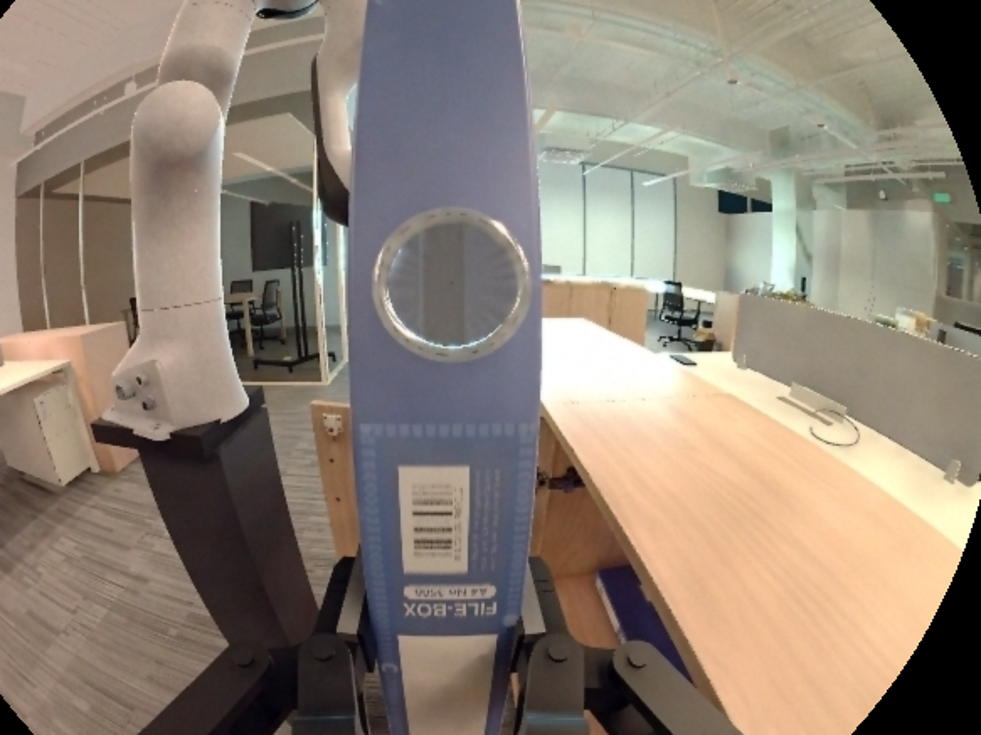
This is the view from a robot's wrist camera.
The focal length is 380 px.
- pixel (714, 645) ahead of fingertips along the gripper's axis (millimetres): 20
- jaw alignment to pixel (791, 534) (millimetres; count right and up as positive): +352, -145
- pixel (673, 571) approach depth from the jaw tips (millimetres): 103
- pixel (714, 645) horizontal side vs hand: right
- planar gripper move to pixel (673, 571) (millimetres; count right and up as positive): +194, -146
